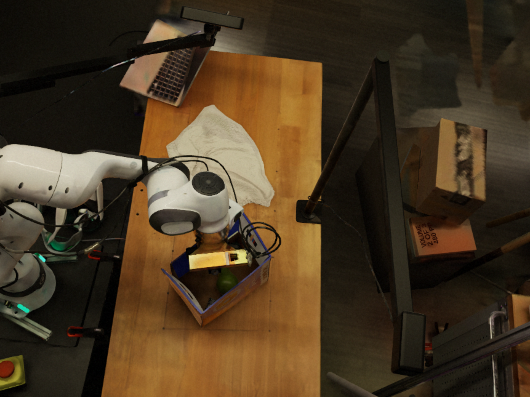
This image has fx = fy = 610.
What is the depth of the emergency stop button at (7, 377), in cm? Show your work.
Actual size ≈ 9.4 cm
Edges: (3, 358), (11, 390)
Apparent size = √((11 − 3)² + (390 − 358)²) = 33 px
Distance from the camera = focal length × actual size / apparent size = 610 × 9.4 / 33 = 173.8 cm
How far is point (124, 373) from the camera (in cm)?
165.5
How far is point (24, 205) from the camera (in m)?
1.466
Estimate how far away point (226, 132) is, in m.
2.024
